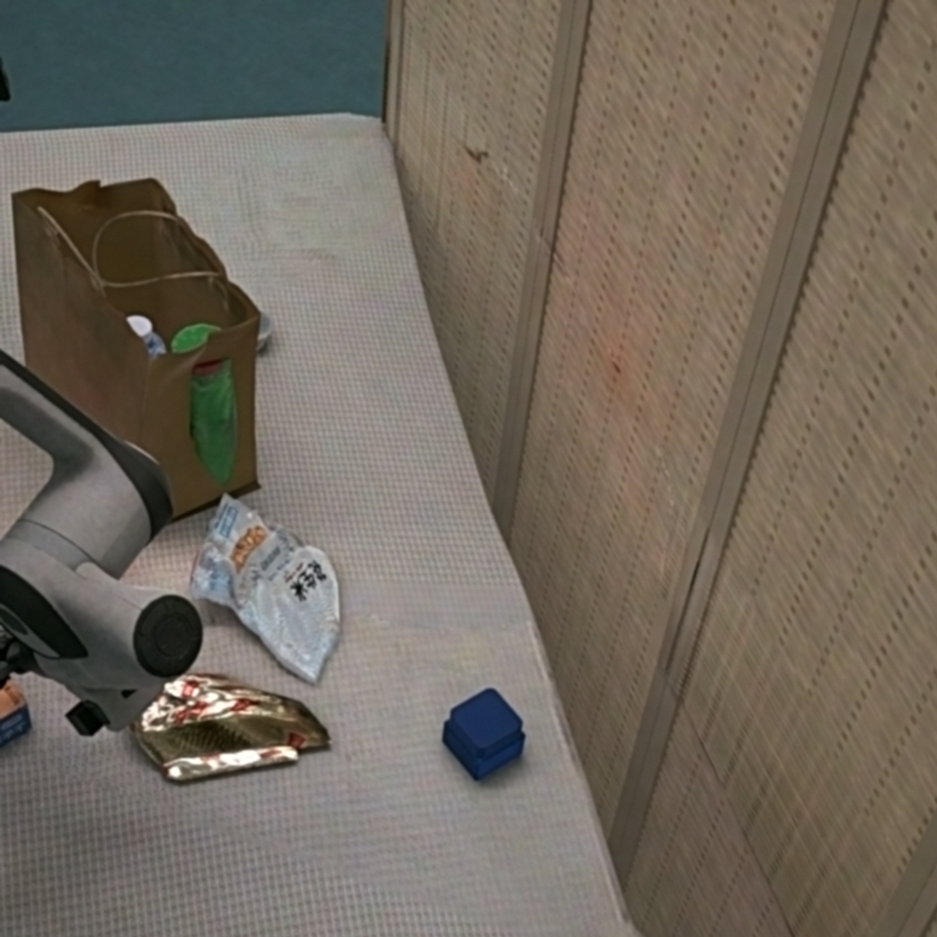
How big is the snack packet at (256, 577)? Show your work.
Actual size ≈ 17.8 cm
Edge pixels: (203, 542), (339, 632)
Size in pixels = √((339 − 203)² + (632 − 542)²) = 163 px
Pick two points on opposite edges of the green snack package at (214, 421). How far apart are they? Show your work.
Actual size ≈ 5.5 cm
Edge pixels: (189, 421), (236, 421)
Size in pixels = 236 − 189 = 47 px
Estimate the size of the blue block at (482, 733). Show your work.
Actual size ≈ 8.4 cm
Edge pixels: (451, 752), (516, 713)
Size in pixels = √((516 − 451)² + (752 − 713)²) = 76 px
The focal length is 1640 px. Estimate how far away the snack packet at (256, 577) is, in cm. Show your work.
Distance = focal length × actual size ÷ size in pixels = 1640 × 17.8 ÷ 163 = 179.1 cm
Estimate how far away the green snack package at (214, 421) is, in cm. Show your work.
Distance = focal length × actual size ÷ size in pixels = 1640 × 5.5 ÷ 47 = 191.9 cm
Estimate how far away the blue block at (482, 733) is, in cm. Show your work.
Distance = focal length × actual size ÷ size in pixels = 1640 × 8.4 ÷ 76 = 181.3 cm
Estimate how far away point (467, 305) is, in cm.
227.5
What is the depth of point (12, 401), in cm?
128.9
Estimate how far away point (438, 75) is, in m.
2.131
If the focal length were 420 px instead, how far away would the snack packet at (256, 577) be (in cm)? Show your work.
Distance = focal length × actual size ÷ size in pixels = 420 × 17.8 ÷ 163 = 45.9 cm
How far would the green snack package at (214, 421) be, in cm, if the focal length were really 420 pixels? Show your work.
Distance = focal length × actual size ÷ size in pixels = 420 × 5.5 ÷ 47 = 49.1 cm
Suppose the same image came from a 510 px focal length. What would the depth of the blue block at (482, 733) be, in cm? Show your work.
Distance = focal length × actual size ÷ size in pixels = 510 × 8.4 ÷ 76 = 56.4 cm
